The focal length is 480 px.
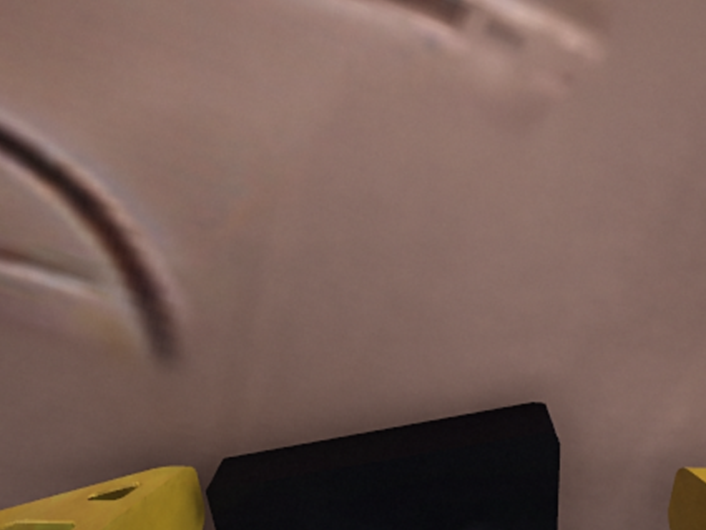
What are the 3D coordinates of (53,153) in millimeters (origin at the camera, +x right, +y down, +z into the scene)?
(-44, -17, 80)

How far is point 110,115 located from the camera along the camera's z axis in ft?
0.250

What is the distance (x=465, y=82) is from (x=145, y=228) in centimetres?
5.5

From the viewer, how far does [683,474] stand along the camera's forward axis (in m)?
0.076

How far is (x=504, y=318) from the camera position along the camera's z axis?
0.258 feet

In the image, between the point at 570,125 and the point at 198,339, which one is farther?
the point at 198,339

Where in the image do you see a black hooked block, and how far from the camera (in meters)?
(346, 524), 0.088 meters

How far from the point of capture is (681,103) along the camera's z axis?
0.063 metres

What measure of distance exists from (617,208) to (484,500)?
0.054 m

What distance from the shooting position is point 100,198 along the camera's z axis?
0.267ft

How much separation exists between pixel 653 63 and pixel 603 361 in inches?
1.88

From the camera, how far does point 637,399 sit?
0.080 m

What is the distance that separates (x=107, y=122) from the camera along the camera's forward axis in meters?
0.077

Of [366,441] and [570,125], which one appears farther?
[366,441]

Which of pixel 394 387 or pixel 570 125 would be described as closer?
pixel 570 125

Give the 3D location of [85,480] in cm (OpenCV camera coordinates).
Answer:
(-5.3, 4.4, 10.5)

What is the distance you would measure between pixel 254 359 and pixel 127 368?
0.077 feet

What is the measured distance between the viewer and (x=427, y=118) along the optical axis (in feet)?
0.227
